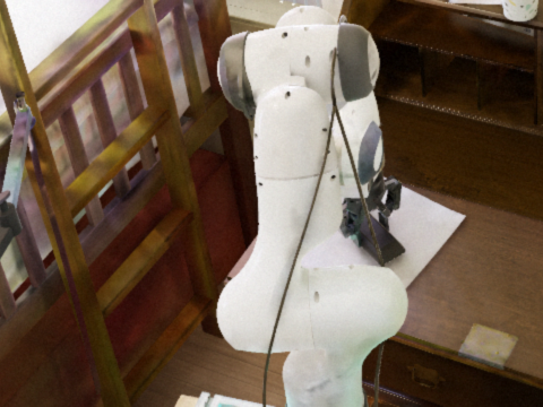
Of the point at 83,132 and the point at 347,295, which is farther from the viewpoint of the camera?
the point at 83,132

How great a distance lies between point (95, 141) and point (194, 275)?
50.3 cm

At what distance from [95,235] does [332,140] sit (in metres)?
1.320

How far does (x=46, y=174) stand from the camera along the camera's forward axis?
105.55 inches

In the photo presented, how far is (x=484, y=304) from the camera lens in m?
2.339

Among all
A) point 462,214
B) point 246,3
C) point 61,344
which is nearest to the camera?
point 462,214

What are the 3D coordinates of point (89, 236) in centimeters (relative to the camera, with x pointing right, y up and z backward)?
(-39.3, -7.2, -299.6)

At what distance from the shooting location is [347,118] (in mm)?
2205

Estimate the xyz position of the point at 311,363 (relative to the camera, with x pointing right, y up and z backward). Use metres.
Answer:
(0.055, -0.221, -1.905)

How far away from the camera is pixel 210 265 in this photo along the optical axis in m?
3.305

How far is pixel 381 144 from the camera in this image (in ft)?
7.384

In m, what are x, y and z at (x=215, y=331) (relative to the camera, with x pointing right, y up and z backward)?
(-0.140, -0.321, -3.453)

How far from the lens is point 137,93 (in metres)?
3.010

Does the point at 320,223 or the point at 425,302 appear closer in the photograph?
the point at 320,223

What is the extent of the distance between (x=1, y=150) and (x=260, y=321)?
1.029 meters

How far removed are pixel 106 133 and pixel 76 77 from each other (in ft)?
0.665

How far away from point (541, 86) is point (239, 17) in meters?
0.909

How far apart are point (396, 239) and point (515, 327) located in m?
0.276

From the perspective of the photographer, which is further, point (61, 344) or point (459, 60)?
point (61, 344)

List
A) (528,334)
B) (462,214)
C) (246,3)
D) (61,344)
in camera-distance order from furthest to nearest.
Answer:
(246,3) → (61,344) → (462,214) → (528,334)

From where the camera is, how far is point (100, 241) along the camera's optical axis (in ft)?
9.951

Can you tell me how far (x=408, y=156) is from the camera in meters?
2.637

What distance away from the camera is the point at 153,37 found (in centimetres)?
285.3
